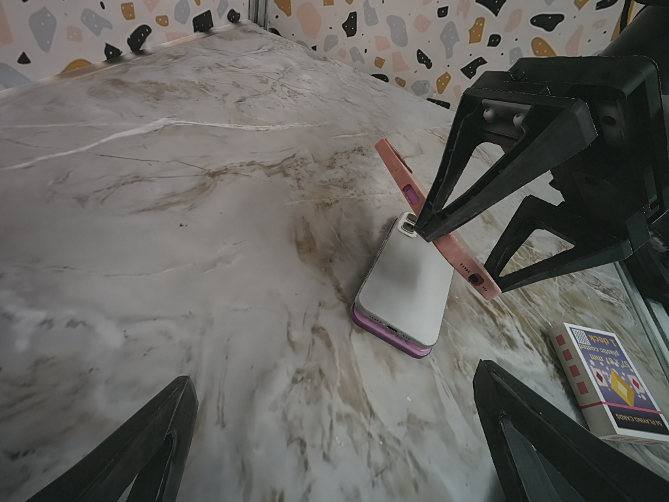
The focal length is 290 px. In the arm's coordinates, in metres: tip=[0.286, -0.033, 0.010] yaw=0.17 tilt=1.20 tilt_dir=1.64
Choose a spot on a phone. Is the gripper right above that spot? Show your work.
Phone: pixel (406, 280)
Spot straight below the gripper: (287, 435)
Gap right in the image ≈ 0.095 m
Gap up in the image ≈ 0.114 m
Image right, in the arm's axes = (cos(yaw), sin(yaw)) = (cos(0.17), sin(0.17)) = (0.986, 0.169)
Image up, in the arm's axes = (-sin(yaw), cos(yaw)) = (-0.169, 0.986)
Move = gap right × image right + gap up × image up = 0.095 × (0.986, 0.169) + 0.114 × (-0.169, 0.986) = (0.074, 0.128) m
Goal = tip + move = (0.286, -0.033) + (0.074, 0.128) = (0.360, 0.095) m
Distance to move = √(0.074² + 0.128²) = 0.148 m
Lined up (within 0.02 m)? 0.148 ≥ 0.02, so no
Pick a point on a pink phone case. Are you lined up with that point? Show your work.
Pink phone case: pixel (457, 251)
Spot straight below the gripper: (287, 435)
Gap right in the image ≈ 0.067 m
Gap up in the image ≈ 0.067 m
Image right, in the arm's axes = (cos(yaw), sin(yaw)) = (cos(0.17), sin(0.17)) = (0.986, 0.169)
Image up, in the arm's axes = (-sin(yaw), cos(yaw)) = (-0.169, 0.986)
Move = gap right × image right + gap up × image up = 0.067 × (0.986, 0.169) + 0.067 × (-0.169, 0.986) = (0.055, 0.077) m
Goal = tip + move = (0.286, -0.033) + (0.055, 0.077) = (0.341, 0.044) m
Distance to move = √(0.055² + 0.077²) = 0.095 m
Lined up (within 0.02 m)? 0.095 ≥ 0.02, so no
